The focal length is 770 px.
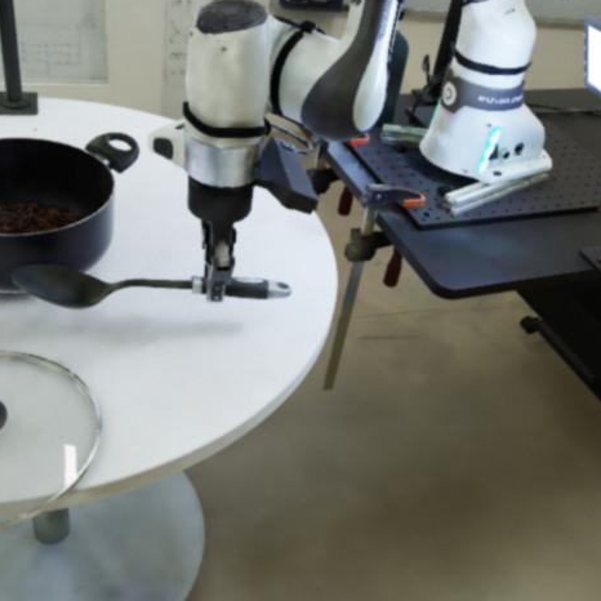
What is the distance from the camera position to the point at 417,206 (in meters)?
1.181

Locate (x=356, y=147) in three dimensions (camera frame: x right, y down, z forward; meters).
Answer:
(0.095, -0.259, 1.308)

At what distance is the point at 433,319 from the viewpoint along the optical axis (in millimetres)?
2267

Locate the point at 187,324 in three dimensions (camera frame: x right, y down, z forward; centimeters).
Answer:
(-14.6, 3.1, 99.7)

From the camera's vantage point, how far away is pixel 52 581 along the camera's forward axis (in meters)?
1.440

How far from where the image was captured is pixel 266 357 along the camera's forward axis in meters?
0.968

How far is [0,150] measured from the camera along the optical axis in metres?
1.095

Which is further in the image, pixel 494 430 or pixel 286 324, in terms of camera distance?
pixel 494 430

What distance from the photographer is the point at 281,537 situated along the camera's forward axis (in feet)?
5.291

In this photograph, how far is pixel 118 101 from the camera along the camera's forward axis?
248.1cm

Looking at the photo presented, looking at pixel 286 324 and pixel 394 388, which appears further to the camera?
pixel 394 388

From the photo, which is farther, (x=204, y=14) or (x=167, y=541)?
(x=167, y=541)

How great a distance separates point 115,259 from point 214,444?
1.158ft

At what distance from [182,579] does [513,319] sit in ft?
4.268

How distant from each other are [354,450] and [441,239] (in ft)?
2.701

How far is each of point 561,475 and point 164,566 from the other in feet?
3.187

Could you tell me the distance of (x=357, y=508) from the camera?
1.696 m
